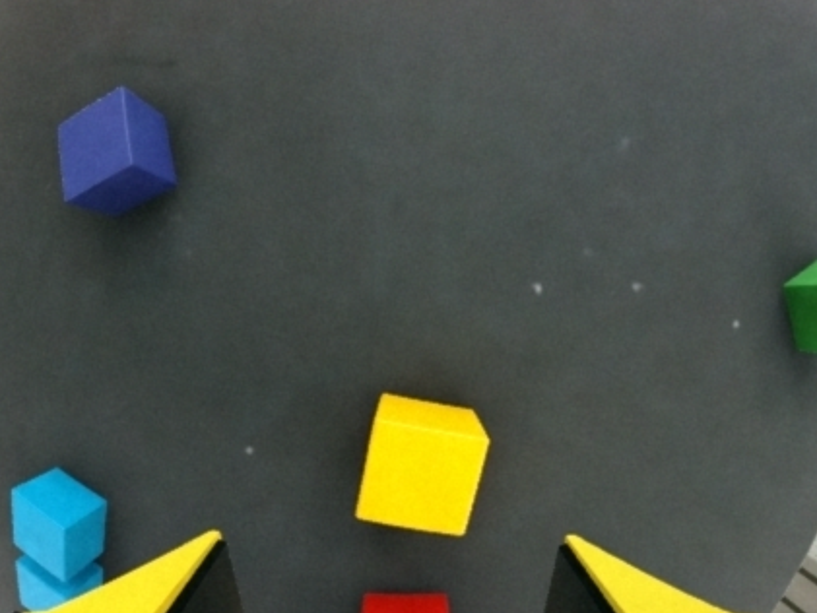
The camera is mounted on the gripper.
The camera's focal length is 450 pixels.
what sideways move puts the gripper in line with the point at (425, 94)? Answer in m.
right by 0.007
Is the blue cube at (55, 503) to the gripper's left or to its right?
left
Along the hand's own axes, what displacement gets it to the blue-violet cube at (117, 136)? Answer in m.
left by 0.088 / up by 0.101 / forward by 0.041
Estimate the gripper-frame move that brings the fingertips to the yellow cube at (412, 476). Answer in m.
right by 0.002 / up by 0.006 / forward by 0.040
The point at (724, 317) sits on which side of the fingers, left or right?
right
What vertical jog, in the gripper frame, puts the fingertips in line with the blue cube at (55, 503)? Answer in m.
down by 0.028
